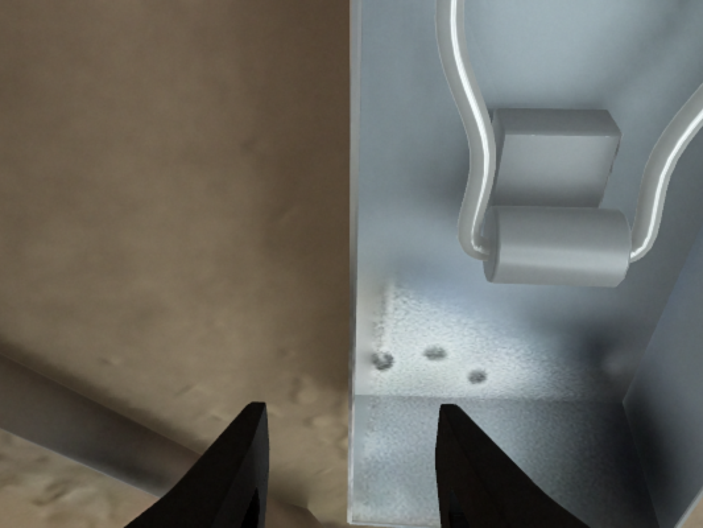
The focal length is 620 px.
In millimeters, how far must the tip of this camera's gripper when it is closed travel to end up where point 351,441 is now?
50

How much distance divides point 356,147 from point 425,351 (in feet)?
0.391

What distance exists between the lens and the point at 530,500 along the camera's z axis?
76mm

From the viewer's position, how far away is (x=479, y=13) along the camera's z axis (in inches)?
5.54

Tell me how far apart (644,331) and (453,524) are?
5.10 inches

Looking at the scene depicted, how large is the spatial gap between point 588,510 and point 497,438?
34 mm

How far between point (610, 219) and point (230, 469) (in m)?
0.103

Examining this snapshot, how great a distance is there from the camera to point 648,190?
0.454 feet

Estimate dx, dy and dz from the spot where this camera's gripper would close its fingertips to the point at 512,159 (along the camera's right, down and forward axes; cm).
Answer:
(3.8, -5.5, 3.5)

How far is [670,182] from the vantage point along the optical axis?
166 mm

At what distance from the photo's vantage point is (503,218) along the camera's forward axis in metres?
0.143

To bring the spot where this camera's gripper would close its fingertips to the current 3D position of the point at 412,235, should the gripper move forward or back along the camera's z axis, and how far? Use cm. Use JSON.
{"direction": "forward", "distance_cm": 6.7}

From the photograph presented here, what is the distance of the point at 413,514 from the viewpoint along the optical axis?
190 millimetres

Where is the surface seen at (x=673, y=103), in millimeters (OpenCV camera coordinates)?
(78, -39, 152)

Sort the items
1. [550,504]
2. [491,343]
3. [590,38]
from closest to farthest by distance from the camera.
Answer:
1. [550,504]
2. [590,38]
3. [491,343]

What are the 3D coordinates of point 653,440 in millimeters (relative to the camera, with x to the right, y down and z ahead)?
(95, 55, 197)

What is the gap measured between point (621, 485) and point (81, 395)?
17.8 centimetres

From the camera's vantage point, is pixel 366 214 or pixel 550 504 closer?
pixel 550 504

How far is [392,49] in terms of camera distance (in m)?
0.146

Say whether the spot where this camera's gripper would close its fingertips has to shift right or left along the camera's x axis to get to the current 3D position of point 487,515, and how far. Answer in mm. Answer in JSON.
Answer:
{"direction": "right", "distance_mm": 17}

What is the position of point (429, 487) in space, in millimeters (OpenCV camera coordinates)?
(25, 71, 198)

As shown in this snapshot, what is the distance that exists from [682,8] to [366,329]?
0.123 m

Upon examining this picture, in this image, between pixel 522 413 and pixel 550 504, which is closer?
pixel 550 504

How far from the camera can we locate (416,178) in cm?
16.8

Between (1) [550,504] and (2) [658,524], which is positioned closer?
(1) [550,504]

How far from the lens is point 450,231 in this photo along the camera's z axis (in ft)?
0.588

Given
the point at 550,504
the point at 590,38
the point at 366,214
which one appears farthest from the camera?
the point at 366,214
